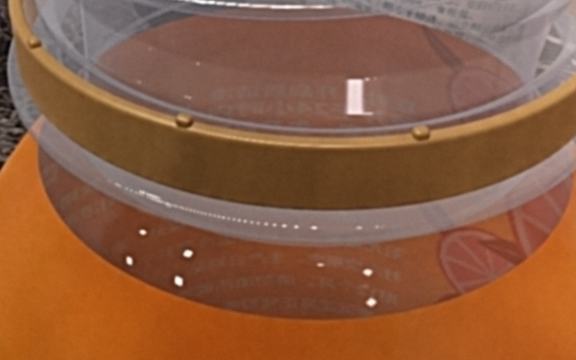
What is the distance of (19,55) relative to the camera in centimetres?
5.6

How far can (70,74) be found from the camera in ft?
0.167

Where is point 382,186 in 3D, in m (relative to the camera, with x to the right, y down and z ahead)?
(0.005, 0.000, 0.048)

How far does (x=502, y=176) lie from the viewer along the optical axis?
0.051m

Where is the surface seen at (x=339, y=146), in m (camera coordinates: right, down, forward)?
(0.003, -0.002, 0.047)

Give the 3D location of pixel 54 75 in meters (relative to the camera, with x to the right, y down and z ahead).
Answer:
(-0.013, -0.006, 0.051)

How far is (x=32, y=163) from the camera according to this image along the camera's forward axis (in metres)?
0.067

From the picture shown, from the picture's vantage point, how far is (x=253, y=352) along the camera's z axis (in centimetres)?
5.5

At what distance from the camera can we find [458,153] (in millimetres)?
48

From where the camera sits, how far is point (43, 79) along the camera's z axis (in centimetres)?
5.3

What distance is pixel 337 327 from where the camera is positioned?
5.5 centimetres

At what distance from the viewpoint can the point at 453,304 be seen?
0.056 m
